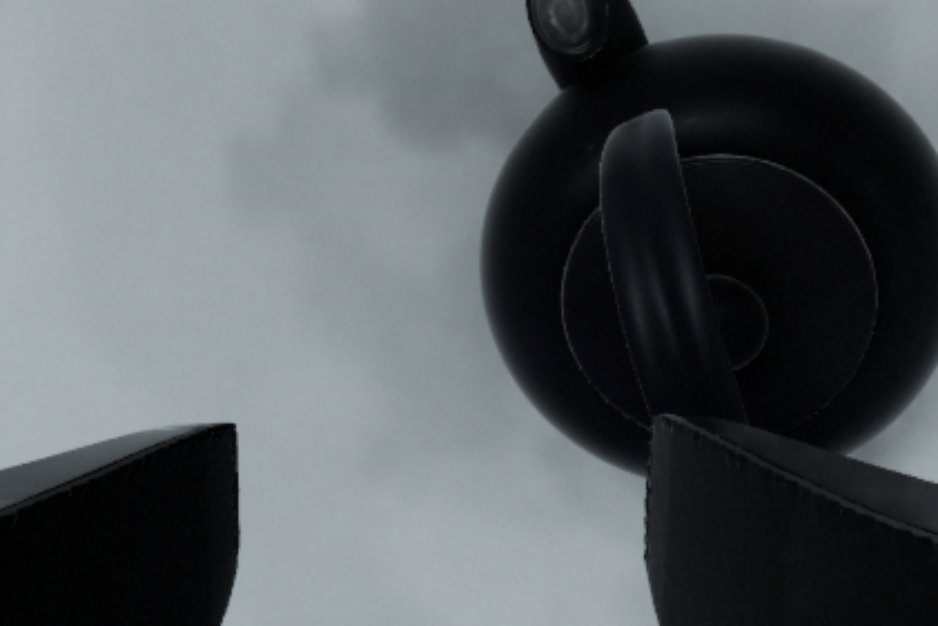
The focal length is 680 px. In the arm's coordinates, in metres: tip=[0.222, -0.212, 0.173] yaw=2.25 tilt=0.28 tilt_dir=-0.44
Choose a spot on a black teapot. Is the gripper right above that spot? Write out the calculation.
Black teapot: at (604, 50)
Spot straight below the gripper: (557, 293)
Error right in the picture ≈ 0.008 m
Error up in the picture ≈ 0.062 m
Picture right, in the arm's axes = (cos(yaw), sin(yaw)) = (cos(2.25), sin(2.25)) = (-0.628, 0.778)
Picture up, in the arm's axes = (-sin(yaw), cos(yaw)) = (-0.778, -0.628)
Move = error right × picture right + error up × picture up = 0.008 × (-0.628, 0.778) + 0.062 × (-0.778, -0.628) = (-0.053, -0.033) m
Goal = tip + move = (0.222, -0.212) + (-0.053, -0.033) = (0.169, -0.245) m
Length of the move = √((-0.053)² + (-0.033)²) = 0.062 m
Lined up (within 0.02 m)? 0.062 ≥ 0.02, so no
